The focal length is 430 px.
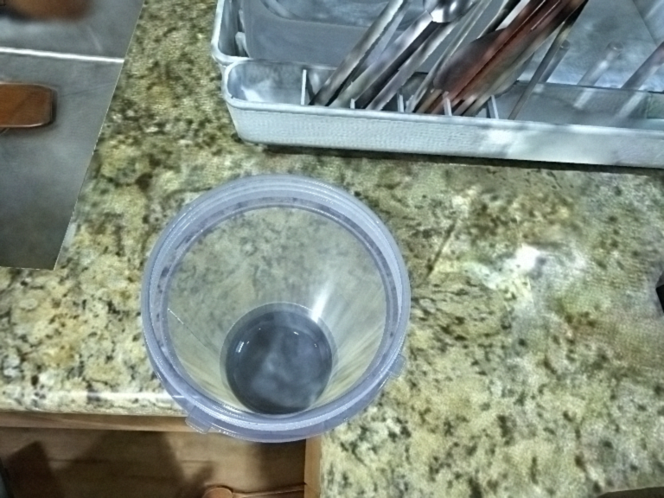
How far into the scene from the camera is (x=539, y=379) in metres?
0.31

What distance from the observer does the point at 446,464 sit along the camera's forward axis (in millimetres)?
279

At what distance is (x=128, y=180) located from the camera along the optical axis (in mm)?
349

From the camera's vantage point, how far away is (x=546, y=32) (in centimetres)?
25.6

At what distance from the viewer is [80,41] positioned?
0.59 m

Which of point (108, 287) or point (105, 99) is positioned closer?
point (108, 287)

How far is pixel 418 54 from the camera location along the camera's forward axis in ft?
0.86

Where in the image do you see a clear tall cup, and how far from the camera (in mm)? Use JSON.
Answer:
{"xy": [264, 343], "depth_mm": 296}

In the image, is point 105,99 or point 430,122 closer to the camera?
point 430,122

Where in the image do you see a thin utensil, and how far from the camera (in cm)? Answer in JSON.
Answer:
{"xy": [527, 92], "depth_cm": 31.1}

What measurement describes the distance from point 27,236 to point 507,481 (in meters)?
0.53

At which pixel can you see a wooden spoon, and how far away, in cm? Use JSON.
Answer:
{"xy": [223, 491], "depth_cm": 98.1}

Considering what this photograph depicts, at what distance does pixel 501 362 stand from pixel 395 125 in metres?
0.19

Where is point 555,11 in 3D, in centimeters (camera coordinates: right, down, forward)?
(13.3, -14.1, 25.3)

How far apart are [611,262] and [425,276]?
16.7cm

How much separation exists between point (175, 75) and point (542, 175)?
1.182ft

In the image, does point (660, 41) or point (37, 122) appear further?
point (37, 122)

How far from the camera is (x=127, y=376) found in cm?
28.2

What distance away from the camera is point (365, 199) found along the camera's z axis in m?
0.37

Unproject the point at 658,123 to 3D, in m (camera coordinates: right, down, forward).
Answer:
(0.266, -0.103, 0.347)
